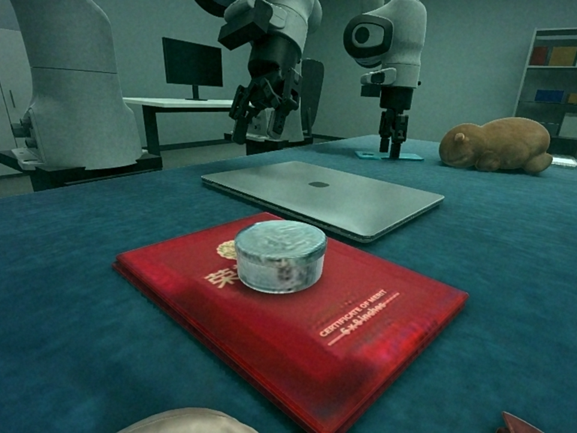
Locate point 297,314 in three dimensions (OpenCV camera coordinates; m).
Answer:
(0.007, 0.061, 0.202)

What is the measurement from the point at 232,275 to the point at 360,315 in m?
0.099

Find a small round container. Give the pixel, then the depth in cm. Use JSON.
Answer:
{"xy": [292, 280], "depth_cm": 21.9}

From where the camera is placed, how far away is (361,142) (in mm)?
1048

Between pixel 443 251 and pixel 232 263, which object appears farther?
pixel 443 251

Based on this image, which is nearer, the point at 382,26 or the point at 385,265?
the point at 385,265

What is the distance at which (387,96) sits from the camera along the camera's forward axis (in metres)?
0.724

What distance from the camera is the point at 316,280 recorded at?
0.234m

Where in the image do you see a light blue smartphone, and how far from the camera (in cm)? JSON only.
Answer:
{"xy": [370, 155], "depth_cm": 77.1}

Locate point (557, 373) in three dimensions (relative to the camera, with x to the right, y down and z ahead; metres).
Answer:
(0.154, 0.090, 0.168)

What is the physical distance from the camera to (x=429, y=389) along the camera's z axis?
0.530 feet

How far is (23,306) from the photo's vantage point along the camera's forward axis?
9.05 inches

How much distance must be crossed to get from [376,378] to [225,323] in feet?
0.299

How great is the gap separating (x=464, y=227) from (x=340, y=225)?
0.164 meters

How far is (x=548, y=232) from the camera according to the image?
1.183 ft

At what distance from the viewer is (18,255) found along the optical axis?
295 mm

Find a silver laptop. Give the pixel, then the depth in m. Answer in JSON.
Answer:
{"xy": [376, 204], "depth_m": 0.398}

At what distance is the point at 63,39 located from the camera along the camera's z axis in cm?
47.5

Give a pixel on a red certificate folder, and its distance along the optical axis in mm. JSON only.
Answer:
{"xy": [285, 343], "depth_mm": 179}

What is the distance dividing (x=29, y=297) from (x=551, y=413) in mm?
321

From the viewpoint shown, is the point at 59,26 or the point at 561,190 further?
the point at 561,190

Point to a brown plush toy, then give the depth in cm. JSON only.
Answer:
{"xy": [527, 140], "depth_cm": 63.9}
